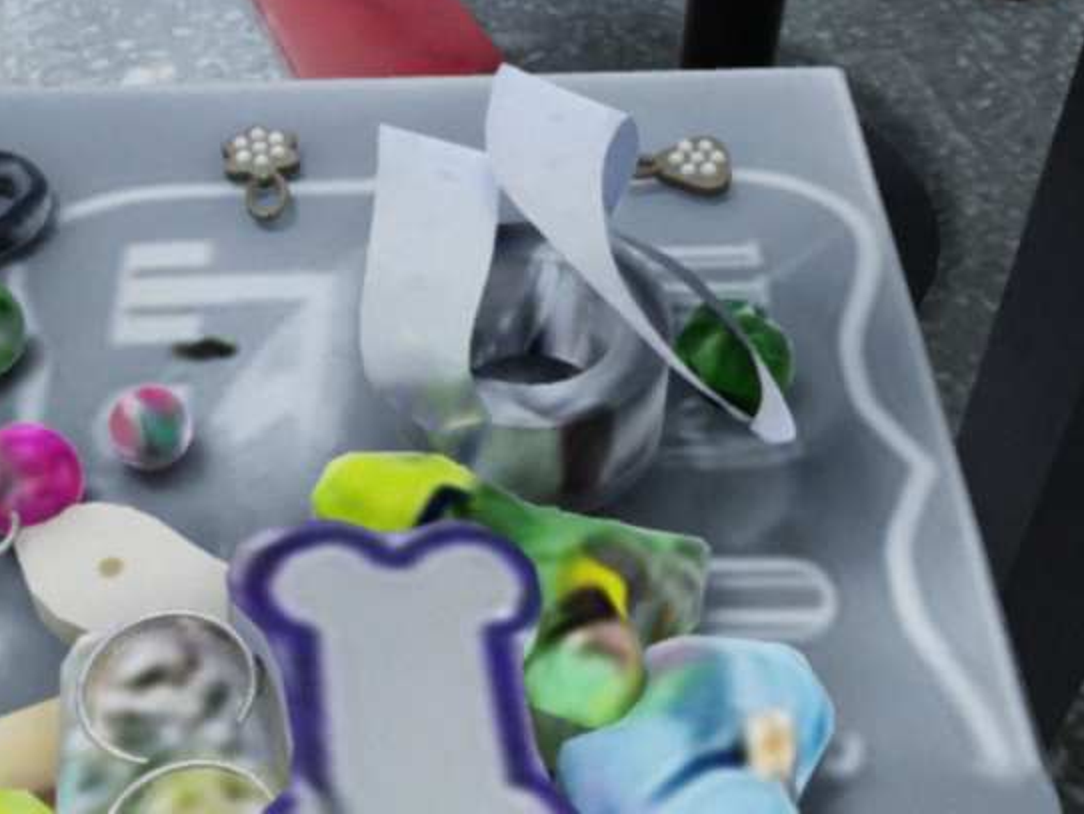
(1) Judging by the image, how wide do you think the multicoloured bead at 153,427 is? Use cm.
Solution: A grasp on the multicoloured bead at 153,427 requires a jaw opening of about 1.2 centimeters.
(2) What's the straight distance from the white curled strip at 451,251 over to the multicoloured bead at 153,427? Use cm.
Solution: A string stretched from the white curled strip at 451,251 to the multicoloured bead at 153,427 would measure 5.3 centimeters.
